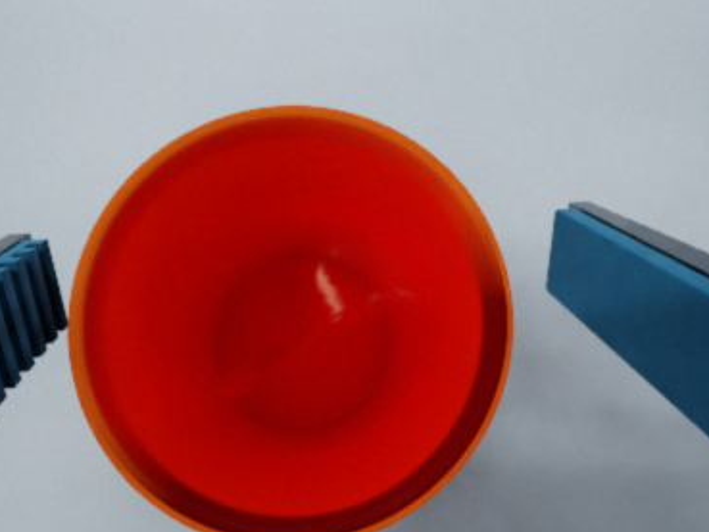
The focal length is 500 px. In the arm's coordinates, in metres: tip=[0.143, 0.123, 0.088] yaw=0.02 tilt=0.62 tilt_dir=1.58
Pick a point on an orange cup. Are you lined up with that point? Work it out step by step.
Orange cup: pixel (294, 242)
Going straight down, the gripper lands at: (309, 314)
Gap right in the image ≈ -0.003 m
Gap up in the image ≈ 0.019 m
Image right, in the arm's axes = (cos(yaw), sin(yaw)) = (cos(0.02), sin(0.02)) = (1.000, 0.020)
Image up, in the arm's axes = (-sin(yaw), cos(yaw)) = (-0.020, 1.000)
Move = gap right · image right + gap up · image up = -0.003 · (1.000, 0.020) + 0.019 · (-0.020, 1.000) = (-0.003, 0.019) m
Target = tip + move = (0.143, 0.123) + (-0.003, 0.019) = (0.140, 0.142) m
Length of the move = √((-0.003)² + 0.019²) = 0.019 m
Lined up (within 0.02 m)? 0.019 < 0.02, so yes
